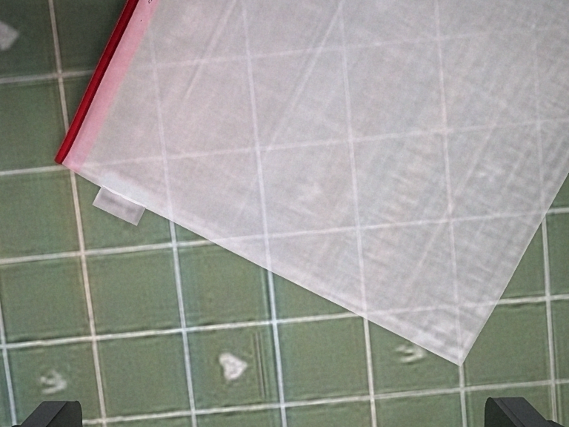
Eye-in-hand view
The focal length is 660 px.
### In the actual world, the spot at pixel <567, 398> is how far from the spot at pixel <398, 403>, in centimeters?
9.4

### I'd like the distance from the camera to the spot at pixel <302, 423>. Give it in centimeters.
37.2

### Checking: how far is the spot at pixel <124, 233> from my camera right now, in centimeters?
36.2

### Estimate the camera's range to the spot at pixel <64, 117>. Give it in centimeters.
35.6

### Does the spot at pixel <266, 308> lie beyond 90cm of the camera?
No.

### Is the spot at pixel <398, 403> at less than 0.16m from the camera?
No.

